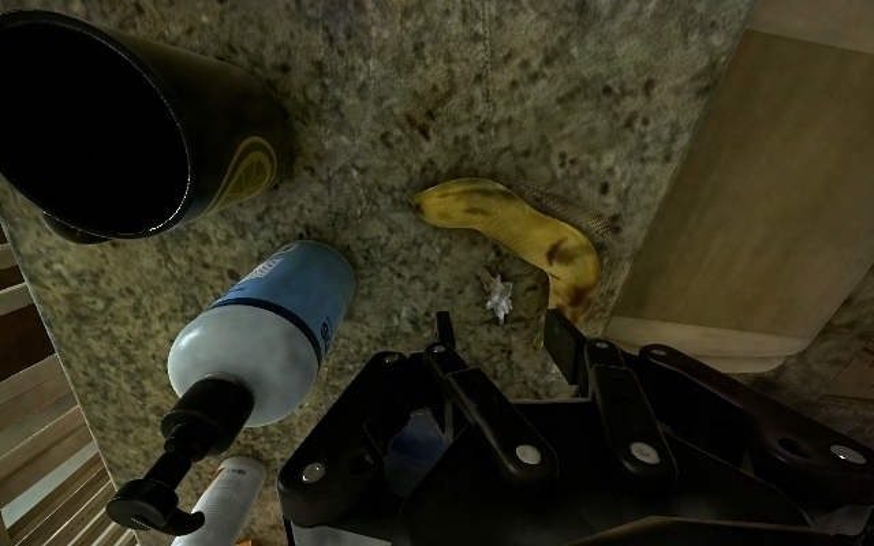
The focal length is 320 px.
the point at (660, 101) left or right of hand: right
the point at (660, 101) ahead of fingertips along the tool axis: 76 mm
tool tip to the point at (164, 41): 260 mm
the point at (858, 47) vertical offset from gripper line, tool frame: up: 184 mm
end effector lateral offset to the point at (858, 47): right: 329 mm
